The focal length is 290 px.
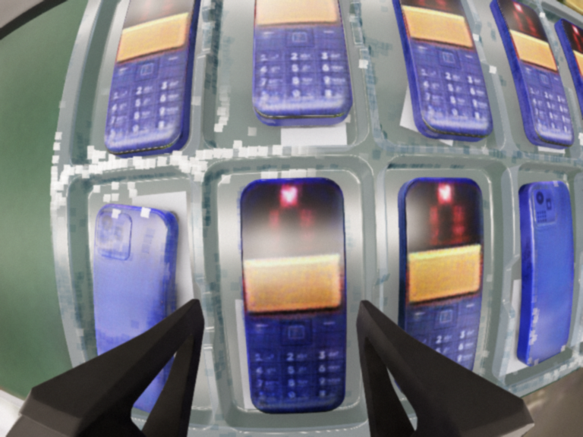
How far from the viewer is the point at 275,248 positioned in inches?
5.61

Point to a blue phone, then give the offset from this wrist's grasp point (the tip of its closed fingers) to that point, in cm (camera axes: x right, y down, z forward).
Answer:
(439, 104), offset (8.7, -10.2, 2.8)

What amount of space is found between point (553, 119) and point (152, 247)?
0.272m

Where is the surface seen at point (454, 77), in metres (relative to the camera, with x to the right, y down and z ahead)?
(0.096, -0.083, 0.142)

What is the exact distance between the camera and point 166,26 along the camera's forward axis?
143mm

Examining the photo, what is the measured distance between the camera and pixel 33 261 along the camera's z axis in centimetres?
15.9

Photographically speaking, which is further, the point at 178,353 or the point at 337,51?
the point at 337,51

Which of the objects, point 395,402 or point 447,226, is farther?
point 447,226

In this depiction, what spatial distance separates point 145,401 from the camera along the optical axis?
5.54 inches

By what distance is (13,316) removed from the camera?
15.9cm

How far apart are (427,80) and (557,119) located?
0.114 m

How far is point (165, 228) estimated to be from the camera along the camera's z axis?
5.50 inches

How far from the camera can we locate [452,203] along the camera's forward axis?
0.473ft

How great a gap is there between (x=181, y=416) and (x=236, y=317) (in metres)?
0.075

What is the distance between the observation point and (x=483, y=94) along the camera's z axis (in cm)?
14.2

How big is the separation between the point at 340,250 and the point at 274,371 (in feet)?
0.236

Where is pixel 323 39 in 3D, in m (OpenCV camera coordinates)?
(0.017, -0.100, 0.142)

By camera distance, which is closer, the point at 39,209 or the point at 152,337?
the point at 152,337
